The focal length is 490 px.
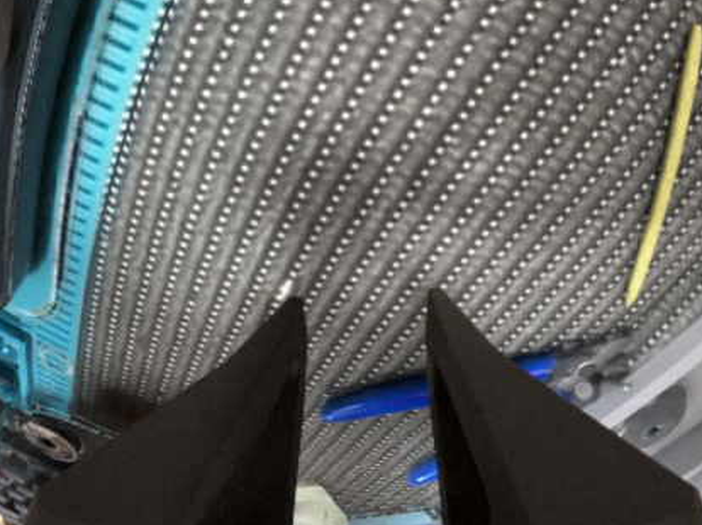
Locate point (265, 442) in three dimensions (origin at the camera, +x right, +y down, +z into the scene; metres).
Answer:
(-0.018, 0.038, 0.098)

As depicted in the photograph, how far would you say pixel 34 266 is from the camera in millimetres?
167

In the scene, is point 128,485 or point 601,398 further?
point 601,398

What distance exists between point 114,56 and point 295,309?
8.7cm

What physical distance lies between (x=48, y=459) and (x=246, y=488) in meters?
0.257

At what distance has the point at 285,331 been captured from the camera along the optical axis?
9.3cm

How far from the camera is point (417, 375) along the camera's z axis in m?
0.189

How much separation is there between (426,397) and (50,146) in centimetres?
16.0

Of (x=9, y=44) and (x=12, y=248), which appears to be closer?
(x=9, y=44)

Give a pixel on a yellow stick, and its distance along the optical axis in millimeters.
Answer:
(677, 139), 123 millimeters

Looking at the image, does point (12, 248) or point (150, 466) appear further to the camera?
point (12, 248)

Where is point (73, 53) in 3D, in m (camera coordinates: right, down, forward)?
(-0.082, -0.057, 0.118)

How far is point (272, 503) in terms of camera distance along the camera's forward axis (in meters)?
0.091

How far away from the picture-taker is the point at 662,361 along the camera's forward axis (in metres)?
0.155

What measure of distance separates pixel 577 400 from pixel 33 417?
11.33 inches

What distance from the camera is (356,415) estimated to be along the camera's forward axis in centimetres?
19.0

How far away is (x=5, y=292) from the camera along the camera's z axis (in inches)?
5.82

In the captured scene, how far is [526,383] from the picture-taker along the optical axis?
0.065 m
